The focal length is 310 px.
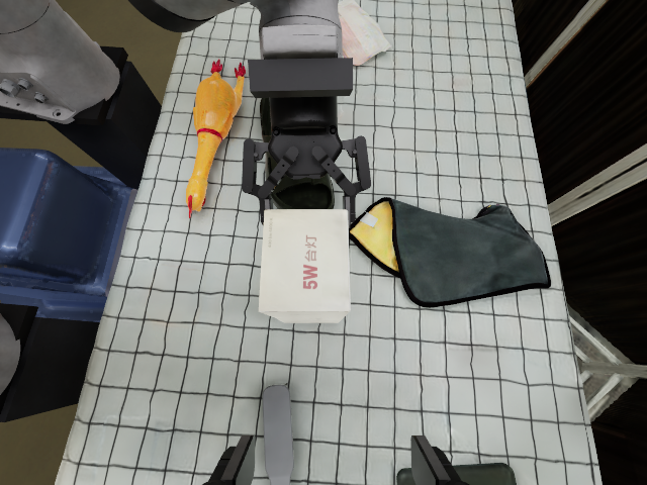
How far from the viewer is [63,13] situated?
1.574 feet

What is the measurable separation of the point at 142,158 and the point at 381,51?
56.4 centimetres

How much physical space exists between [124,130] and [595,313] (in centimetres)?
130.9

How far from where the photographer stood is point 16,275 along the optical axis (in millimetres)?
547

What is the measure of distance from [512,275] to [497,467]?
25.9 centimetres

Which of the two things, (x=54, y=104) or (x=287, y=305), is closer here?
(x=287, y=305)

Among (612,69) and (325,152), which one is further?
(612,69)

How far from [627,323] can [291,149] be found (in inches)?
41.40

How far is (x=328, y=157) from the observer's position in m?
0.34

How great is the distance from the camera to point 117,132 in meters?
0.61

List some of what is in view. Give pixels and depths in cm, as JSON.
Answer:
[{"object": "orange rubber chicken", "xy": [214, 107], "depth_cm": 51.0}, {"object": "gray brush", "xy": [277, 416], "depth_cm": 39.6}, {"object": "white lamp box", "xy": [310, 237], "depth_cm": 29.4}]

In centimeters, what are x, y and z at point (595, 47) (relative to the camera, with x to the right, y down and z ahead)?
(64.7, -46.2, 73.1)

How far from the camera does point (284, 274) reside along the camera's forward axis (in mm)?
284

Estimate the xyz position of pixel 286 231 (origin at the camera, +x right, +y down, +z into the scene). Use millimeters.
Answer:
(-36, -10, 296)

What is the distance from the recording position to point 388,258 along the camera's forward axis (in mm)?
483

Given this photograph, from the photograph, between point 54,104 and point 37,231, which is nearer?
point 37,231

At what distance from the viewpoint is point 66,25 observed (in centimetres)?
48.1

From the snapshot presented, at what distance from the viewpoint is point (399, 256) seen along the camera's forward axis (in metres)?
0.47
